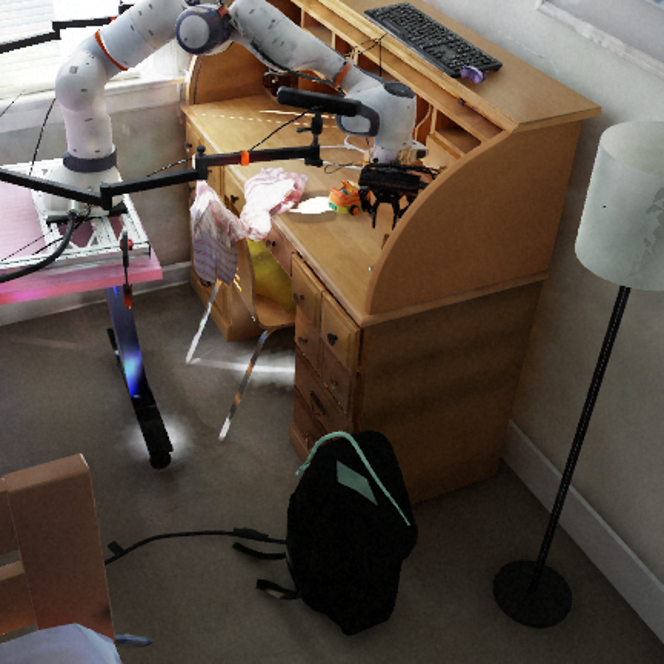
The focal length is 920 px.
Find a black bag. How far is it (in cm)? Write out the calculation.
Pixel: (332, 547)
Edge pixels: (297, 599), (400, 470)
Apparent size = √((400 - 297)² + (599 - 470)²) = 165 px
True size ≈ 40.2 cm
Depth = focal length · true size / apparent size = 920 · 40.2 / 165 = 224.1 cm
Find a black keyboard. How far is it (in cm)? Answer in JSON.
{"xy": [458, 54], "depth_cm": 218.5}
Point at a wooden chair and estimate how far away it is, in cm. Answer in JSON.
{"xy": [263, 311], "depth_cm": 264.9}
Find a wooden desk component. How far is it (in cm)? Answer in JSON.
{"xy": [466, 122], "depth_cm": 205.6}
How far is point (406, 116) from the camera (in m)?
2.009
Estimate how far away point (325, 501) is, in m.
2.185
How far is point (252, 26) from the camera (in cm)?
201.8
